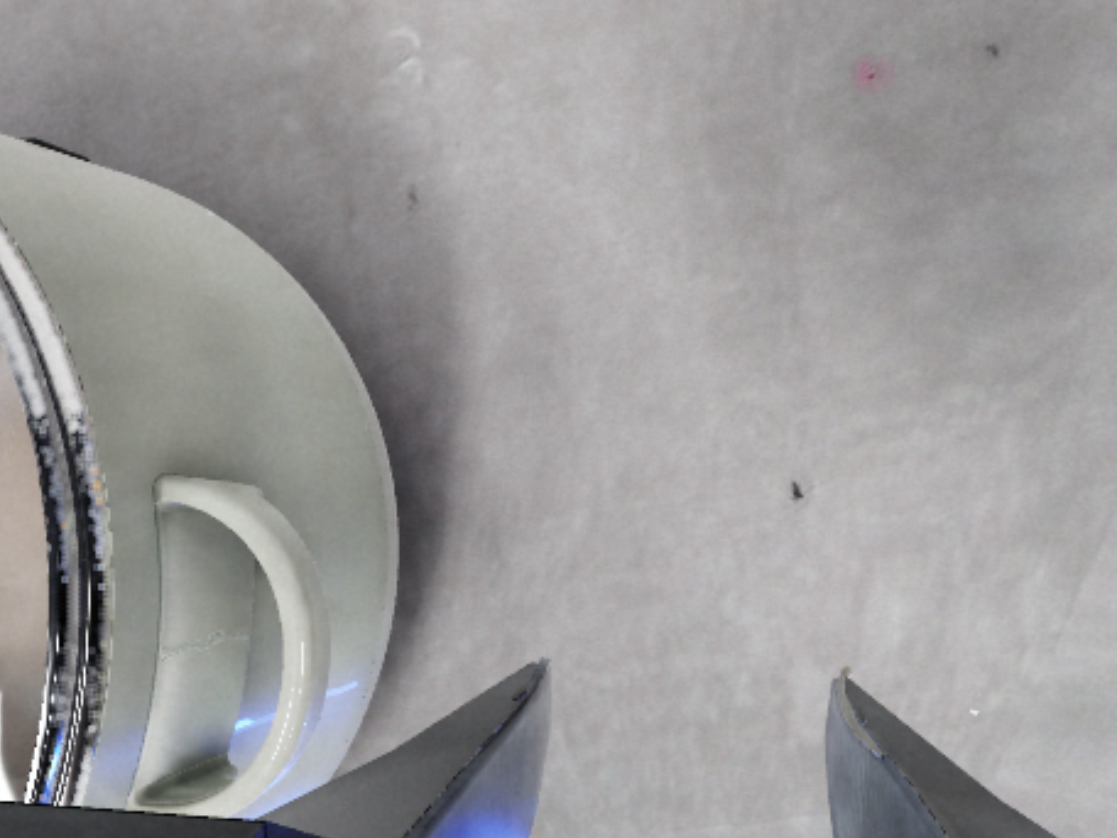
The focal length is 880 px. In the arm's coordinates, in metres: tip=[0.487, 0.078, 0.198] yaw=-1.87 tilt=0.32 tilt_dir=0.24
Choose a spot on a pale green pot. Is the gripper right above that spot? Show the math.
Pale green pot: at (206, 535)
Spot straight below the gripper: (764, 572)
Gap right in the image ≈ -0.112 m
Gap up in the image ≈ 0.010 m
Image right, in the arm's axes = (cos(yaw), sin(yaw)) = (cos(-1.87), sin(-1.87)) = (-0.295, -0.956)
Image up, in the arm's axes = (-sin(yaw), cos(yaw)) = (0.956, -0.295)
Move = gap right * image right + gap up * image up = -0.112 * (-0.295, -0.956) + 0.010 * (0.956, -0.295) = (0.043, 0.104) m
Goal = tip + move = (0.487, 0.078) + (0.043, 0.104) = (0.530, 0.182) m
Distance to move = sqrt(0.043^2 + 0.104^2) = 0.113 m
Lined up (within 0.02 m)? 0.113 >= 0.02, so no
